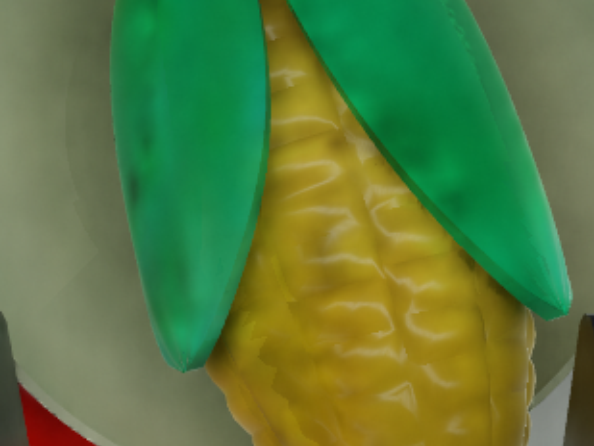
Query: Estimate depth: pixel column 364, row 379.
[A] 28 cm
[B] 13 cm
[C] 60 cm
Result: B
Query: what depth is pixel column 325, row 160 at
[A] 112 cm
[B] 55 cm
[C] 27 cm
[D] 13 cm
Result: D
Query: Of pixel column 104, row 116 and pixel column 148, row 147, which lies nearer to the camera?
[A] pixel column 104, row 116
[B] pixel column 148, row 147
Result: B
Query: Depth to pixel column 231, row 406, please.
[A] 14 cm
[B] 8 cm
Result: A
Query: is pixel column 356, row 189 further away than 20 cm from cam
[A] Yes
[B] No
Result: B
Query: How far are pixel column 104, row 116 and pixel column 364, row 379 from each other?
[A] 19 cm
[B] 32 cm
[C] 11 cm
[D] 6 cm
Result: D
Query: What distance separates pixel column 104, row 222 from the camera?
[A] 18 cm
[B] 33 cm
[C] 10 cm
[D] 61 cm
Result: A
